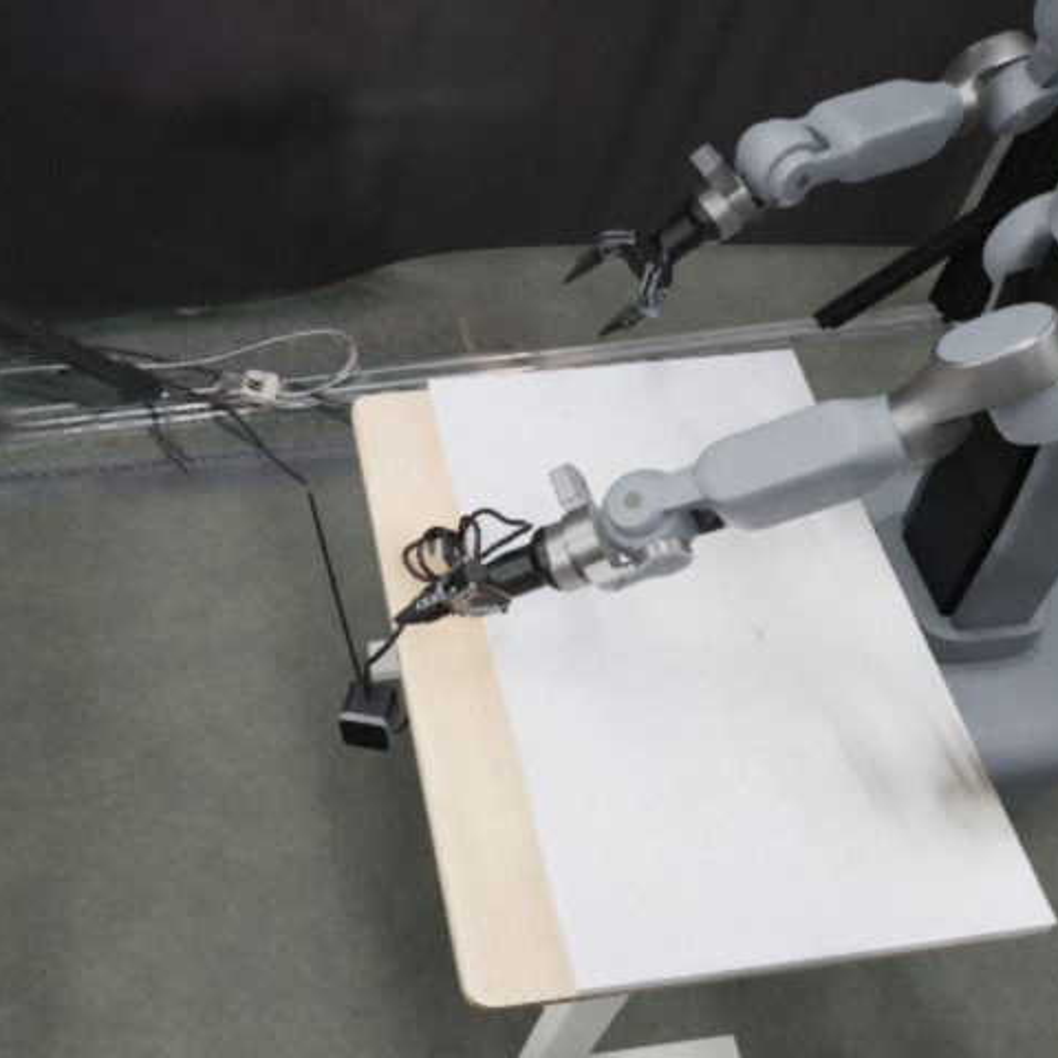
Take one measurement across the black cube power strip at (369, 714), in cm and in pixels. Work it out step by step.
Real size ≈ 7.8 cm
Edge pixels: (361, 746), (377, 685)
Size in the image = √((377 − 361)² + (746 − 685)²) = 63 px
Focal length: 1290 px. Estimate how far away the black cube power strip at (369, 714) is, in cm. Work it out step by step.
Depth = focal length × real size ÷ size in the image = 1290 × 7.8 ÷ 63 = 159.7 cm
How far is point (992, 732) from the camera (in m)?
1.88
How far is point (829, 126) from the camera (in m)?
1.57
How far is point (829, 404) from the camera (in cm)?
118.5
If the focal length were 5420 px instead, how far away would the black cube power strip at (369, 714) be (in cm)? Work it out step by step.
Depth = focal length × real size ÷ size in the image = 5420 × 7.8 ÷ 63 = 671.0 cm
